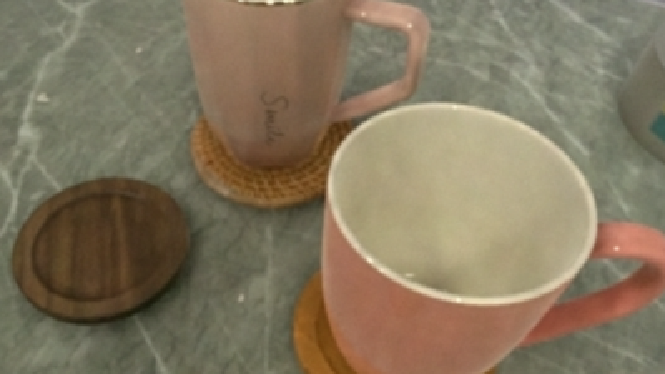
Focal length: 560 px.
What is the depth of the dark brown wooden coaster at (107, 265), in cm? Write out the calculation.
Actual size ≈ 8.9 cm
Edge pixels: (21, 291), (181, 211)
Apparent size = √((181 - 21)² + (291 - 211)²) = 179 px
Distance = focal length · actual size / apparent size = 560 · 8.9 / 179 = 27.8 cm
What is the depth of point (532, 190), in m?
0.202
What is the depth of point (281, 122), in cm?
28.2
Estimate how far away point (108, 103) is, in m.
0.372
